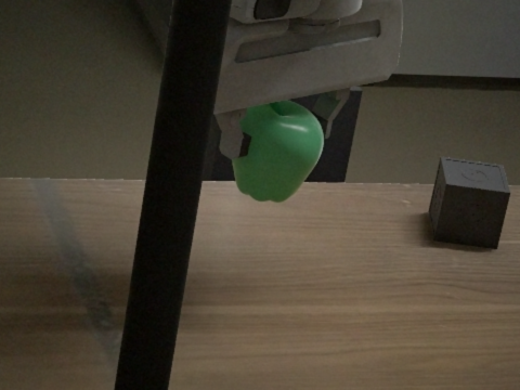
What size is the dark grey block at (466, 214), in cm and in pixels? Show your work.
True size ≈ 7.4 cm
Opposite edges: (463, 244), (474, 161)
Size in the image = √((474 - 463)² + (244 - 161)²) = 84 px
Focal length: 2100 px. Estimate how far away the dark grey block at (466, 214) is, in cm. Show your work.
Depth = focal length · true size / size in the image = 2100 · 7.4 / 84 = 185.0 cm
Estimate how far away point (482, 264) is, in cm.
173.9
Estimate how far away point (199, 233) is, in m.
1.708
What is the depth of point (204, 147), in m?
0.804
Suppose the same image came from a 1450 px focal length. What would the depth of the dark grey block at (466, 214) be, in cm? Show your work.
Depth = focal length · true size / size in the image = 1450 · 7.4 / 84 = 127.7 cm
